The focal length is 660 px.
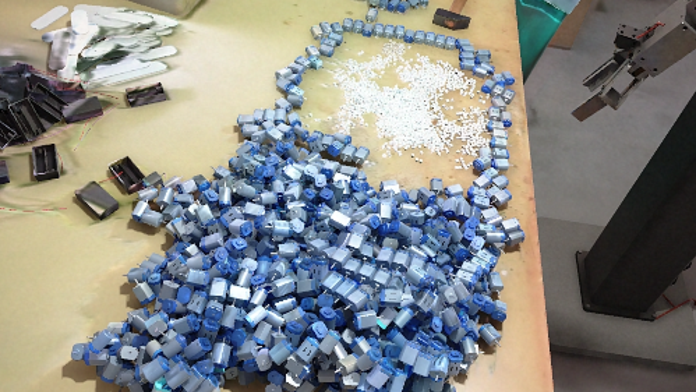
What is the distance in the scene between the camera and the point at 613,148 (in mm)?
2236

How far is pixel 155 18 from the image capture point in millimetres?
1225

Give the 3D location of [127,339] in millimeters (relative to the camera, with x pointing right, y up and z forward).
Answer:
(-264, -172, 790)

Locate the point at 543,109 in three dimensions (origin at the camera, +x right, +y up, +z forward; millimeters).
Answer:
(691, 306, 2329)

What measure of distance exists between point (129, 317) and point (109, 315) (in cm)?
3.5

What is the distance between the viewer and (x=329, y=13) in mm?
1305

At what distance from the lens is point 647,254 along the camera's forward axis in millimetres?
1565

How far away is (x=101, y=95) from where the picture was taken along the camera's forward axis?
42.89 inches

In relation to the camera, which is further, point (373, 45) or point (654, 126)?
point (654, 126)

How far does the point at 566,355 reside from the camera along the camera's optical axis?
67.20 inches

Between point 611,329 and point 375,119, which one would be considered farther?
point 611,329

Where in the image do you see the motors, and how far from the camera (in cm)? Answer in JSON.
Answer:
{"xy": [289, 74], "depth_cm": 114.8}

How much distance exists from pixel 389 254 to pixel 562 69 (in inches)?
75.58

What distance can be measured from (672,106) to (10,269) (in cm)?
229.4

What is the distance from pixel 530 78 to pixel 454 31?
122.3 centimetres

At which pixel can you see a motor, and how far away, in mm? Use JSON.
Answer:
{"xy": [433, 364], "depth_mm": 754}

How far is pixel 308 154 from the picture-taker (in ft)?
3.388

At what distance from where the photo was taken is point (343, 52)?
1230 mm

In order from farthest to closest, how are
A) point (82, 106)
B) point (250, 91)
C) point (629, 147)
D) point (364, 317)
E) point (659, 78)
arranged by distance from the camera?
point (659, 78)
point (629, 147)
point (250, 91)
point (82, 106)
point (364, 317)
